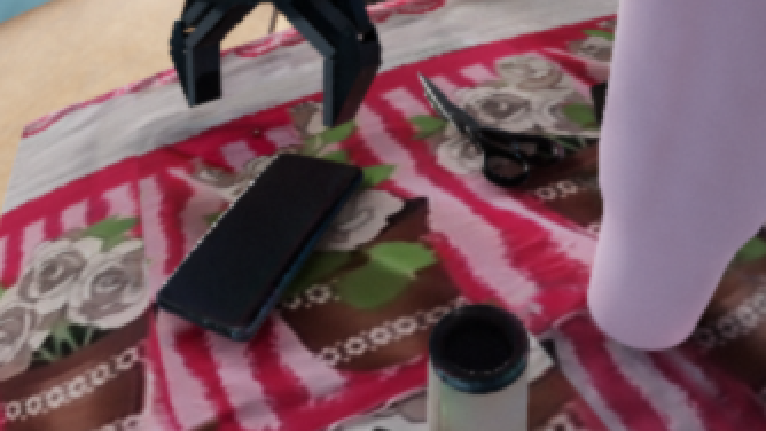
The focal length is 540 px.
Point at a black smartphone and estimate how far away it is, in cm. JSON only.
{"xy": [299, 205], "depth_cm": 35.7}
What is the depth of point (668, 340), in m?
0.27
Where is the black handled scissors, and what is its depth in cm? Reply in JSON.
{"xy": [455, 118], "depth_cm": 44.1}
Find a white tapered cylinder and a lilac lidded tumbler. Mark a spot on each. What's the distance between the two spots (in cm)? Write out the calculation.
White tapered cylinder: at (480, 356), depth ≈ 19.2 cm
Lilac lidded tumbler: at (682, 200), depth ≈ 19.8 cm
Offset in the image plane ≈ 9.6 cm
Depth offset = 19.8 - 19.2 = 0.6 cm
Straight-line distance = √(offset in the image plane² + depth offset²) = √(9.6² + 0.6²) = 9.6 cm
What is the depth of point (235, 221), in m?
0.35
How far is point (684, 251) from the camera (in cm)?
21.7
